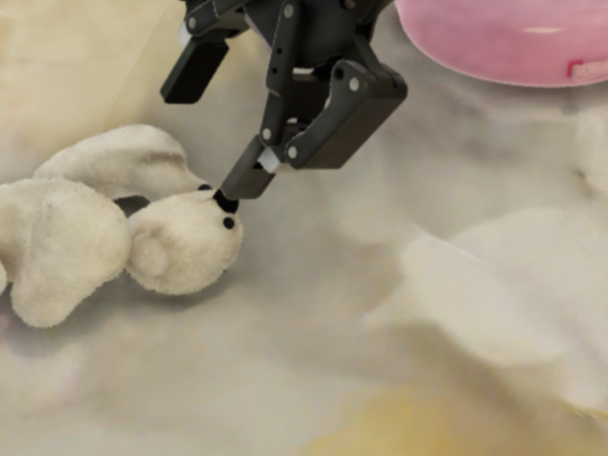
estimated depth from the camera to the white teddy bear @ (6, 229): 77 centimeters
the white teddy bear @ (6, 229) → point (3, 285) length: 3 centimeters
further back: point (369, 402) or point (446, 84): point (446, 84)
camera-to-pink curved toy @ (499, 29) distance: 84 centimeters
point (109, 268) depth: 77 centimeters
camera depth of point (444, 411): 77 centimeters
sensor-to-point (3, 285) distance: 76 centimeters
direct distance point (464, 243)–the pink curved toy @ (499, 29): 11 centimeters
